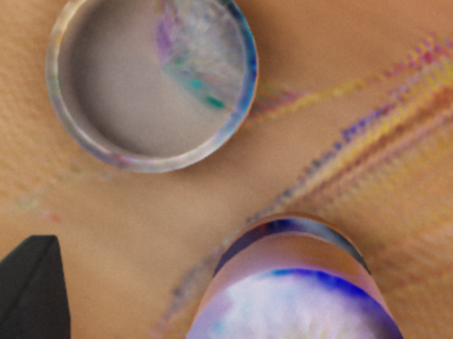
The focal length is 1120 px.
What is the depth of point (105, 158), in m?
0.141
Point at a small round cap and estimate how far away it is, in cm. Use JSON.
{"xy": [131, 53], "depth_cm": 15.2}
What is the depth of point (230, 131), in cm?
14.1
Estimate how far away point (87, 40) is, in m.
0.152
